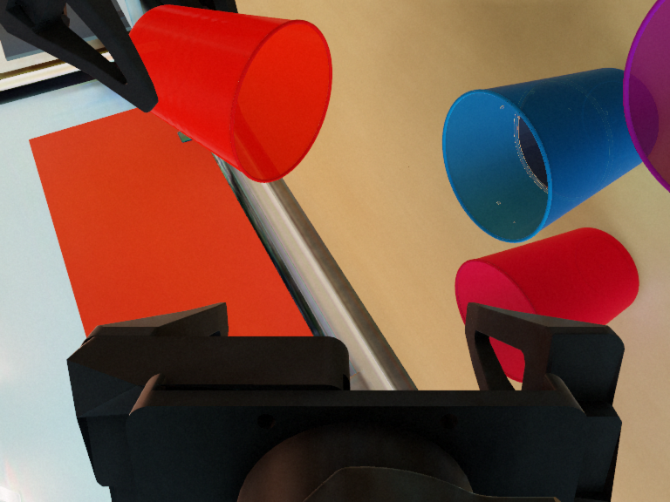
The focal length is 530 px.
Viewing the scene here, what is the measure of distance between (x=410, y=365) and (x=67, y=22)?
54.4 centimetres

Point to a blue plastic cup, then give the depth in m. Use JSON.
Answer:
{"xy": [550, 148], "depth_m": 0.222}

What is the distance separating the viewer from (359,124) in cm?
56.3

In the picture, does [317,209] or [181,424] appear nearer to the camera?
[181,424]

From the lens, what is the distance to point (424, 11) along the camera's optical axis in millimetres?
392

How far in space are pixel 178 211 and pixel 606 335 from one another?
2.873 feet

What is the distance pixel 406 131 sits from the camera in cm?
48.1

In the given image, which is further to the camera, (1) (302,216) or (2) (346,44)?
(1) (302,216)

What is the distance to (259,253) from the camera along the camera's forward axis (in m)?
0.893

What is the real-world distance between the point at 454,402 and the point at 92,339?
9.3cm

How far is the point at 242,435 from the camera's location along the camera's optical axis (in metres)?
0.118

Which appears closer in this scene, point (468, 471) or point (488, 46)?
point (468, 471)

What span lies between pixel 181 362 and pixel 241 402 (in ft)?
0.083

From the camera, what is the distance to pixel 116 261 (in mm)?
872

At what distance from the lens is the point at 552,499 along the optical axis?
9.6 centimetres

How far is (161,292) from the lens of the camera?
2.760 feet

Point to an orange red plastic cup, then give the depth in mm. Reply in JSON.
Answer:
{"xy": [277, 78], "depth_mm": 287}

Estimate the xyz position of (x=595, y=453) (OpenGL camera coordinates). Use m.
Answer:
(0.072, -0.056, -0.147)

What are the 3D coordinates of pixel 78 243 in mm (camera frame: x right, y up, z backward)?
(-431, 12, -891)
